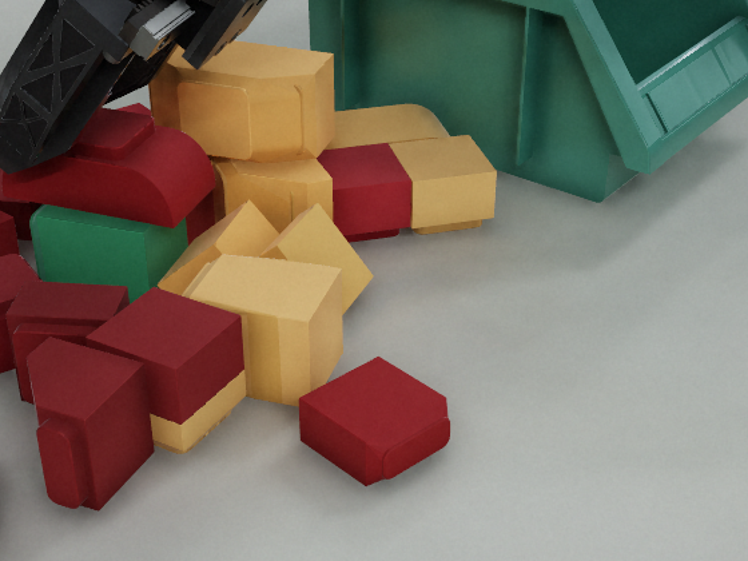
1. Hey, which is nearer the camera, the yellow block at (456, 191) or the red block at (388, 412)?
red block
2. Width across the red block at (388, 412), please. In centimeters, please. Round it. Just the number.
4
3. Ignore everything else; how wide is the yellow block at (456, 191) in centimeters? Round it. Just the number.
3
